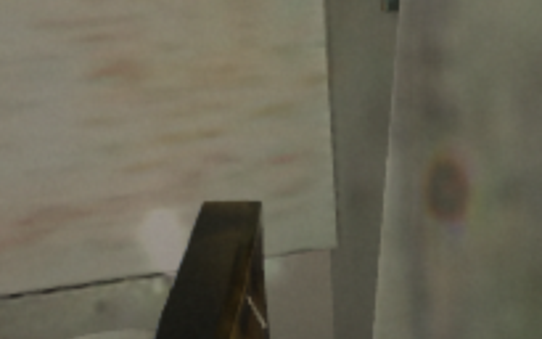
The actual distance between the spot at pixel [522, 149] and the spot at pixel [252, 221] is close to 0.046m.
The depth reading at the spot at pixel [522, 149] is 0.175m.
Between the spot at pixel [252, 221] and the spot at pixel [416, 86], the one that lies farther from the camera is the spot at pixel [416, 86].
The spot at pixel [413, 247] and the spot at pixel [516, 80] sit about 0.031m from each other.
